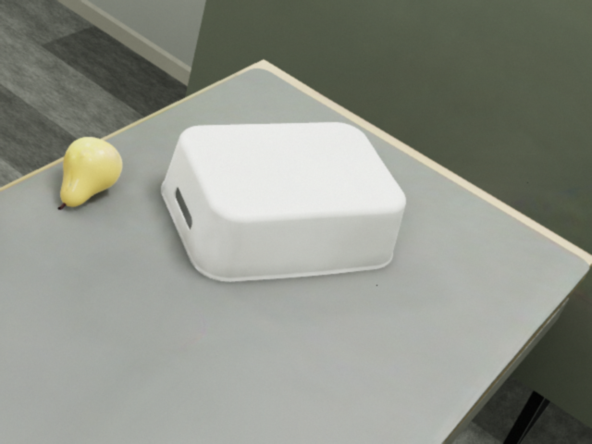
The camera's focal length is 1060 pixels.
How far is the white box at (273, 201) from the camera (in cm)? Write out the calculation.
True size ≈ 29.8 cm
Endpoints: (166, 204), (406, 198)
Apparent size = sqrt((406 - 166)^2 + (204 - 198)^2) = 240 px
Depth = focal length * true size / apparent size = 1060 * 29.8 / 240 = 131.6 cm
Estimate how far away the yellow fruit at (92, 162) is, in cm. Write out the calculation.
True size ≈ 7.4 cm
Endpoints: (88, 198), (95, 138)
Apparent size = sqrt((95 - 88)^2 + (198 - 138)^2) = 60 px
Depth = focal length * true size / apparent size = 1060 * 7.4 / 60 = 130.7 cm
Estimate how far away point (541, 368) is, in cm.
203.5
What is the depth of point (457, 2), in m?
1.82
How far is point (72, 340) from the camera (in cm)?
113.3
